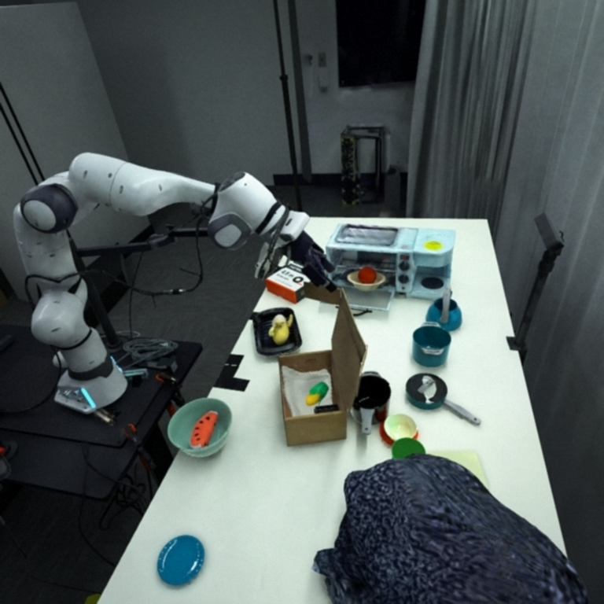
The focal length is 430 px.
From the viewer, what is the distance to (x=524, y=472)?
1.005 meters

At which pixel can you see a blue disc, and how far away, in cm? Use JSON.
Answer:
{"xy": [170, 562], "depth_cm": 90.9}

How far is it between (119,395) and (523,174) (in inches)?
93.18

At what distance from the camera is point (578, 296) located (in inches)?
60.25

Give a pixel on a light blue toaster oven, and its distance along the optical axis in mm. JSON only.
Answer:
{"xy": [421, 267], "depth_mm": 1627}

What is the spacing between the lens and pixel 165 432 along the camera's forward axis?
2171 millimetres

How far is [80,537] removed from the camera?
1.770 metres

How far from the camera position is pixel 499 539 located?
74.3 cm

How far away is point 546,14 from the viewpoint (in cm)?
204.4

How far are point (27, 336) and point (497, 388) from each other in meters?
1.742

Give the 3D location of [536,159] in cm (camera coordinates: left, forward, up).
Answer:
(-116.9, 212.7, 71.1)

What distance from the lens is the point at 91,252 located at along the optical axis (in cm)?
137.3

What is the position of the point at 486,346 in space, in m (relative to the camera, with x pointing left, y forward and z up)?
(-0.586, 1.356, -0.141)

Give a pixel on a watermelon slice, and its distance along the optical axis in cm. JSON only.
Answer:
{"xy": [205, 427], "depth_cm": 112.8}

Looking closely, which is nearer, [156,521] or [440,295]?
[156,521]

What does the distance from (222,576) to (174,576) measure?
0.329 feet

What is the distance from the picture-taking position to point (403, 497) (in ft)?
2.593

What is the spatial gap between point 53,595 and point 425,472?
159.2 centimetres

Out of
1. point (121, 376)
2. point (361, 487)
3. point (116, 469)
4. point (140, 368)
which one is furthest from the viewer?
point (140, 368)
